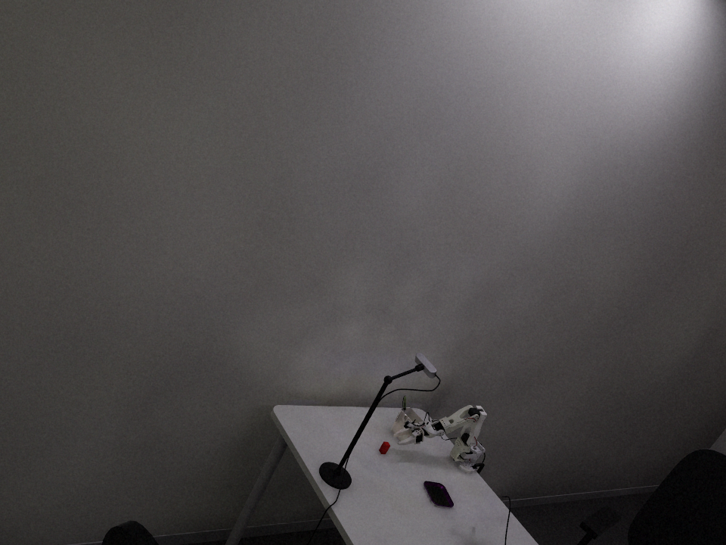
Input: Need depth of the spot at pixel <260, 38> from the camera. Use a full sentence.
Output: The spot at pixel <260, 38> appears at a camera distance of 1.65m.
Input: distance between the spot at pixel <530, 312> and the spot at pixel <282, 207>? Use a full sentence.
Output: The spot at pixel <530, 312> and the spot at pixel <282, 207> are 1.37m apart.
Input: What's the spatial distance between the spot at pixel <578, 44> and the spot at pixel <35, 29>? Use a full sentence.
Output: As the crow flies, the spot at pixel <578, 44> to the spot at pixel <35, 29> is 1.63m.
Input: closer one? the spot at pixel <35, 29> / the spot at pixel <602, 132>
Use a full sentence.
Output: Between the spot at pixel <35, 29> and the spot at pixel <602, 132>, the one that comes first in depth is the spot at pixel <35, 29>.
Input: Camera-to-spot at pixel <578, 44> range? Use a full sentence.
Output: Along the camera's viewing axis, the spot at pixel <578, 44> is 2.20m out.
Input: From this vantage point, how far off is the spot at pixel <530, 312>? Use a full sentence.
Output: The photo places the spot at pixel <530, 312> at a depth of 2.88m.
Input: What's the depth to the spot at pixel <282, 207>? Tell me briefly.
Output: The depth of the spot at pixel <282, 207> is 1.95m.
Input: How far back from the lens is the spot at pixel <6, 465>? Use a full sentence.
Output: The distance from the camera to the spot at pixel <6, 465> is 1.93m.
